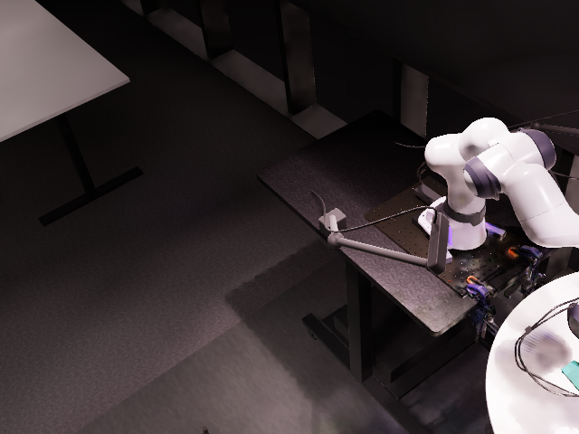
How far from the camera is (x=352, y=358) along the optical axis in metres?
2.864

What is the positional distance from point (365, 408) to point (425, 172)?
1.122m

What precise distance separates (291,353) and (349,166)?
1.089 m

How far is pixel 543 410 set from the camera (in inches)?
69.16

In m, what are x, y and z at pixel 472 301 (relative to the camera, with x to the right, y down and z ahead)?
(0.545, 0.252, 2.029)

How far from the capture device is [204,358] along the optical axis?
10.624 feet

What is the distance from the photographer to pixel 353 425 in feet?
9.564

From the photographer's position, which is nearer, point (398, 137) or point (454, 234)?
point (454, 234)

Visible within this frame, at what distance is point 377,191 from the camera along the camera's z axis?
95.02 inches

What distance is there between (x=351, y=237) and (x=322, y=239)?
108mm

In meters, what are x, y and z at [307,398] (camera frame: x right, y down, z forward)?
(0.078, 0.800, 3.031)

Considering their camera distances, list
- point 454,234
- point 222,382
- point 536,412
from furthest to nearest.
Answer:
1. point 222,382
2. point 454,234
3. point 536,412

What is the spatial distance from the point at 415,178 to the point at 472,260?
0.436 m

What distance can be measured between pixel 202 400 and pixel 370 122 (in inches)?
56.55

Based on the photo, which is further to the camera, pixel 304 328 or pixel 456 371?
pixel 304 328

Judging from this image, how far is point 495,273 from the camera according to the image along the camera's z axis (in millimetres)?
2091

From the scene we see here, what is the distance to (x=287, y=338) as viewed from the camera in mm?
3269

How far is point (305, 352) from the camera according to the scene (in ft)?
10.510

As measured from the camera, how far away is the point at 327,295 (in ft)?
11.250

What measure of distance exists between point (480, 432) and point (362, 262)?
3.741 ft

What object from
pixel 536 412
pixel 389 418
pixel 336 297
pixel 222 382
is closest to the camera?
pixel 536 412

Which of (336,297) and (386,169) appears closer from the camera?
(386,169)

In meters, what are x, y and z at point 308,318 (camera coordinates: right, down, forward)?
(0.090, 0.470, 3.170)
